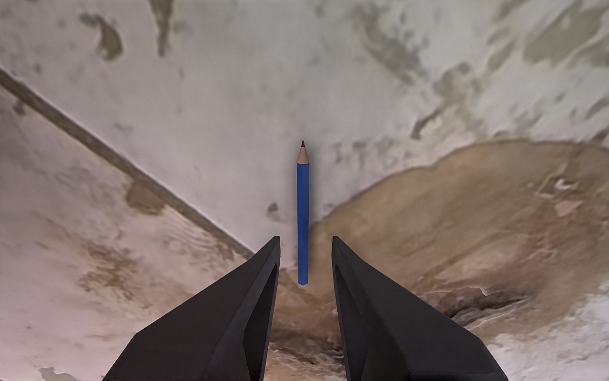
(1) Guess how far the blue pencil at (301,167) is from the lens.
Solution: Roughly 10.0 cm.
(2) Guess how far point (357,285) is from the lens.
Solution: Roughly 6.6 cm.
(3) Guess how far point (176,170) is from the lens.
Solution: Roughly 10.8 cm.
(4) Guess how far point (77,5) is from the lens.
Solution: Roughly 8.0 cm.
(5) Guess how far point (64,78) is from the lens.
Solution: Roughly 9.0 cm.
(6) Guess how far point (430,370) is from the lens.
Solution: Roughly 3.6 cm.
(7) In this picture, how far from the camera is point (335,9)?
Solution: Roughly 8.0 cm from the viewpoint.
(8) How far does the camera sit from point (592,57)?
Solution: About 8.7 cm.
